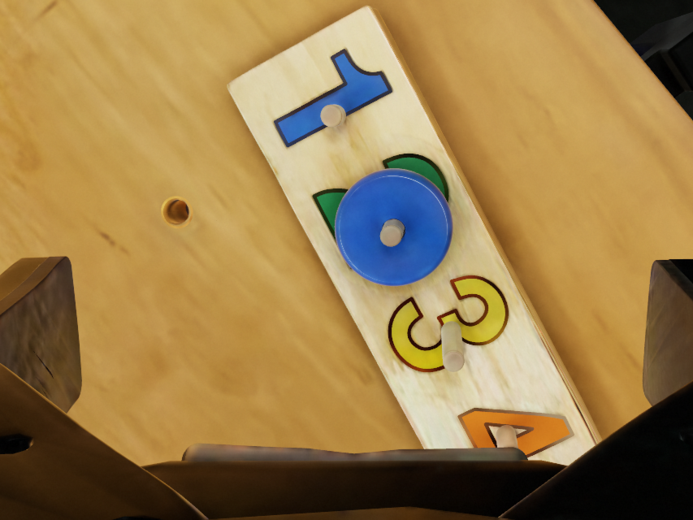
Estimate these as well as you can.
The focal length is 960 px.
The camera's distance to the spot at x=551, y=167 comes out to thirty-two centimetres.
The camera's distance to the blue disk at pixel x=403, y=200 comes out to thirty-one centimetres.
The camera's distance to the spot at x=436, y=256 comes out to thirty-one centimetres.
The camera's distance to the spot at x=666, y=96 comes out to thirty-one centimetres.
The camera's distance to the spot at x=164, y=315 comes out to thirty-four centimetres.
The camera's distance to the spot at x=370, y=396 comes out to thirty-four centimetres.
